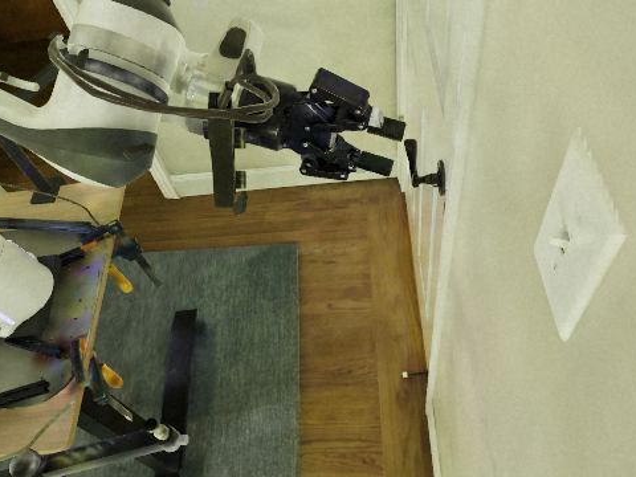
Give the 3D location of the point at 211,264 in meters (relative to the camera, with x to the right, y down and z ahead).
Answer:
(-0.409, 0.099, 2.012)

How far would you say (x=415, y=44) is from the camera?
3.999 ft

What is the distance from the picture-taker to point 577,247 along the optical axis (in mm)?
325

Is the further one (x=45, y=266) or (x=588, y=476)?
(x=45, y=266)

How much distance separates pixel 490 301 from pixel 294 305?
1293 millimetres

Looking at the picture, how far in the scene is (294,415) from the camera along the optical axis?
1.634 metres

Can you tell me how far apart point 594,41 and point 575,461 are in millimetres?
278

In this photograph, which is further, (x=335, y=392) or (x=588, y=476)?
(x=335, y=392)

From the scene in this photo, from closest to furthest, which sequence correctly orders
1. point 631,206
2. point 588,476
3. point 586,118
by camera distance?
point 631,206 → point 586,118 → point 588,476

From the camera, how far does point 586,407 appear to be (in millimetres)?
343

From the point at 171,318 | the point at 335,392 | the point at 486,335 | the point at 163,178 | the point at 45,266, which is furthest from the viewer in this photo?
the point at 163,178

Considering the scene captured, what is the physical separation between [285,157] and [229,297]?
0.587 metres

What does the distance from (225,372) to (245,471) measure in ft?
1.052

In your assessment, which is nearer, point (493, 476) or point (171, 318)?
point (493, 476)

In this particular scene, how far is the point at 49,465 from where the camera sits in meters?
0.550

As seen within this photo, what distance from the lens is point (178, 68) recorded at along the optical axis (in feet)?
1.748

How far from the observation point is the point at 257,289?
1.919 metres

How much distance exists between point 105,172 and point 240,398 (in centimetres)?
134.7

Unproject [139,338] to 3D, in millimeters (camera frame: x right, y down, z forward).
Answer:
(-634, 356, 1864)

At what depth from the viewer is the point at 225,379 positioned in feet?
5.682

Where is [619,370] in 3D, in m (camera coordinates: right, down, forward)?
(0.166, 0.073, 0.291)

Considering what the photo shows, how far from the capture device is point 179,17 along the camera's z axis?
5.179 ft

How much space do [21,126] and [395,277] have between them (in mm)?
1537
